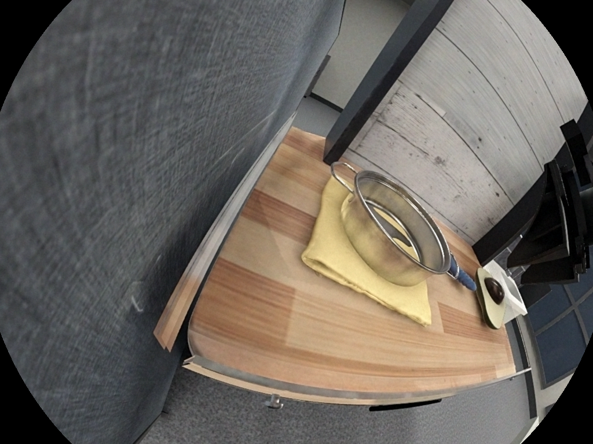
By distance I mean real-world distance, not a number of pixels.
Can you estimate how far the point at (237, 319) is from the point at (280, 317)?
2.0 centimeters
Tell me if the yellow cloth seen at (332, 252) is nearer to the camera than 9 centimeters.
no
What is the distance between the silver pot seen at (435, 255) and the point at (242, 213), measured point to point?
15.2 centimeters
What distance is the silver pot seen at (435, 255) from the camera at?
15.3 centimeters
